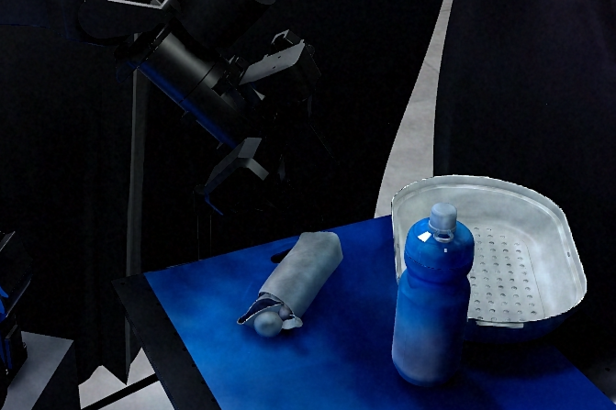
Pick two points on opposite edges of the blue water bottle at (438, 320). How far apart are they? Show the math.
Actual size ≈ 7.2 cm
Edges: (395, 316), (465, 324)
Apparent size = √((465 − 395)² + (324 − 316)²) = 70 px
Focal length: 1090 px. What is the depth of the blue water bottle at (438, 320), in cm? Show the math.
Distance = focal length × actual size / apparent size = 1090 × 7.2 / 70 = 112.1 cm
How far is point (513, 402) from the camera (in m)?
1.155
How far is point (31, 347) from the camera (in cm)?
122.3
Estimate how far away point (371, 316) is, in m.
1.274
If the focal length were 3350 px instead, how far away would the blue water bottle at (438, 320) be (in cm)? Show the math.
Distance = focal length × actual size / apparent size = 3350 × 7.2 / 70 = 344.6 cm
